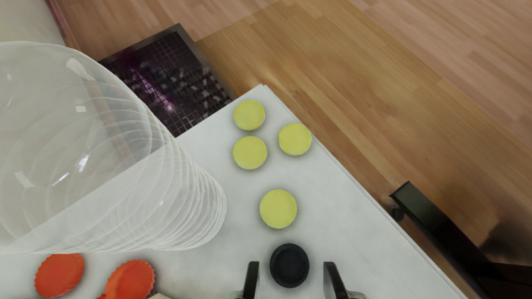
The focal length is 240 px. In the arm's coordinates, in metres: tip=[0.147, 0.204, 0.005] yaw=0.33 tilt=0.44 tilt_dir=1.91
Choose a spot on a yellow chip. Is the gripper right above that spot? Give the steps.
Yellow chip: at (279, 211)
Going straight down, the gripper lands at: (289, 271)
Offset right in the picture ≈ -0.008 m
Offset up in the picture ≈ 0.046 m
Picture right, in the arm's axes = (cos(yaw), sin(yaw)) = (cos(0.33), sin(0.33)) = (0.946, 0.324)
Picture up, in the arm's axes = (-sin(yaw), cos(yaw)) = (-0.324, 0.946)
Move = offset right × picture right + offset up × picture up = -0.008 × (0.946, 0.324) + 0.046 × (-0.324, 0.946) = (-0.022, 0.041) m
New position = tip + move = (0.147, 0.204) + (-0.022, 0.041) = (0.125, 0.245) m
Length of the move = √((-0.022)² + 0.041²) = 0.047 m
Lined up (within 0.02 m)? 0.047 ≥ 0.02, so no
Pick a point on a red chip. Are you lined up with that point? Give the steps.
Red chip: at (61, 273)
Going straight down, the gripper lands at: (289, 271)
Offset right in the picture ≈ -0.178 m
Offset up in the picture ≈ -0.001 m
Picture right, in the arm's axes = (cos(yaw), sin(yaw)) = (cos(0.33), sin(0.33)) = (0.946, 0.324)
Picture up, in the arm's axes = (-sin(yaw), cos(yaw)) = (-0.324, 0.946)
Move = offset right × picture right + offset up × picture up = -0.178 × (0.946, 0.324) + (-0.001) × (-0.324, 0.946) = (-0.168, -0.059) m
New position = tip + move = (0.147, 0.204) + (-0.168, -0.059) = (-0.021, 0.145) m
Length of the move = √((-0.168)² + (-0.059)²) = 0.178 m
Lined up (within 0.02 m)? 0.178 ≥ 0.02, so no
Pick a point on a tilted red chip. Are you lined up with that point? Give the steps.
Tilted red chip: at (128, 281)
Going straight down, the gripper lands at: (289, 271)
Offset right in the picture ≈ -0.122 m
Offset up in the picture ≈ -0.006 m
Picture right, in the arm's axes = (cos(yaw), sin(yaw)) = (cos(0.33), sin(0.33)) = (0.946, 0.324)
Picture up, in the arm's axes = (-sin(yaw), cos(yaw)) = (-0.324, 0.946)
Move = offset right × picture right + offset up × picture up = -0.122 × (0.946, 0.324) + (-0.006) × (-0.324, 0.946) = (-0.113, -0.045) m
New position = tip + move = (0.147, 0.204) + (-0.113, -0.045) = (0.034, 0.159) m
Length of the move = √((-0.113)² + (-0.045)²) = 0.122 m
Lined up (within 0.02 m)? 0.122 ≥ 0.02, so no
